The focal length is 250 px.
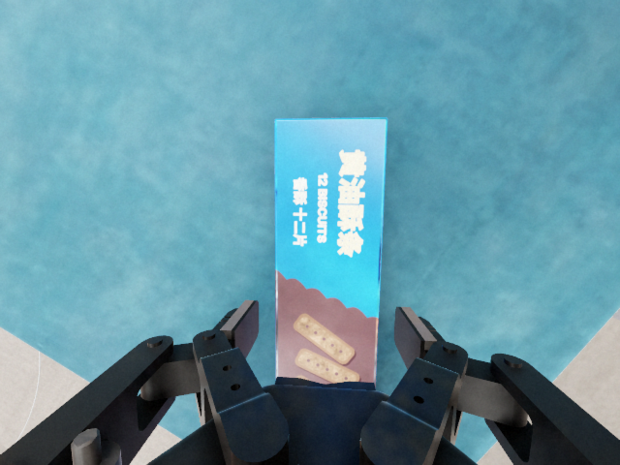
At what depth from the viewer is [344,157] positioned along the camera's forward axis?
120 millimetres

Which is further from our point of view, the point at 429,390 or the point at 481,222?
the point at 481,222

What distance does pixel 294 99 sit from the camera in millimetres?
163

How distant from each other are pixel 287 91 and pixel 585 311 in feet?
0.802

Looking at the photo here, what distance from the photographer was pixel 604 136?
0.153 metres

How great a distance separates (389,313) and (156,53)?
0.236 meters

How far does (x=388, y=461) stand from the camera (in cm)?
4.6

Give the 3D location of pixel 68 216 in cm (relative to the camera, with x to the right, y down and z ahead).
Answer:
(-17.8, -1.2, 18.4)

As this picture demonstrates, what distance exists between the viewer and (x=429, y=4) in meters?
0.151

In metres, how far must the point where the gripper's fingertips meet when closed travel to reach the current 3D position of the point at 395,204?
0.086

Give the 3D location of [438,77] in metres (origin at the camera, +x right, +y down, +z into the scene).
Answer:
(0.080, -0.097, 0.156)

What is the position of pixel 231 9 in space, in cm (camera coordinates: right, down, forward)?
(-5.0, -14.3, 16.0)

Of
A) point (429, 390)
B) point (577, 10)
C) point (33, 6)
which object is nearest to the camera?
point (429, 390)

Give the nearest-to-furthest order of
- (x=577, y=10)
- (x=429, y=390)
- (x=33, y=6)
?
1. (x=429, y=390)
2. (x=577, y=10)
3. (x=33, y=6)

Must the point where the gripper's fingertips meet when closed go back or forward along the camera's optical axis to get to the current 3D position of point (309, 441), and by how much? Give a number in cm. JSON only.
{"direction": "back", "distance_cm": 8.7}

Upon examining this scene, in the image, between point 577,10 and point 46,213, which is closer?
point 577,10

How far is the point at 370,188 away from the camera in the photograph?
0.120 meters

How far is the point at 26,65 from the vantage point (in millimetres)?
174

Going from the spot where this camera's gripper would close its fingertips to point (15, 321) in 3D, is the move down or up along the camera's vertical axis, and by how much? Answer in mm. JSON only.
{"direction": "down", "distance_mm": 21}

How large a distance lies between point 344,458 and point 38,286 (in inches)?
10.13

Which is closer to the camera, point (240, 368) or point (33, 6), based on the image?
point (240, 368)

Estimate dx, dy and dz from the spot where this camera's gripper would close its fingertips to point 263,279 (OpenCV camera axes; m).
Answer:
(-0.042, -0.016, 0.033)

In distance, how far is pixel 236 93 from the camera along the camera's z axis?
166 mm

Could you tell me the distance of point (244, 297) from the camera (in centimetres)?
18.2

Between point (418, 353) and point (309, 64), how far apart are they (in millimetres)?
174

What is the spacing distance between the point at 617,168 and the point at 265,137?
221 millimetres

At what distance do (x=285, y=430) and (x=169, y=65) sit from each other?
21.0 centimetres
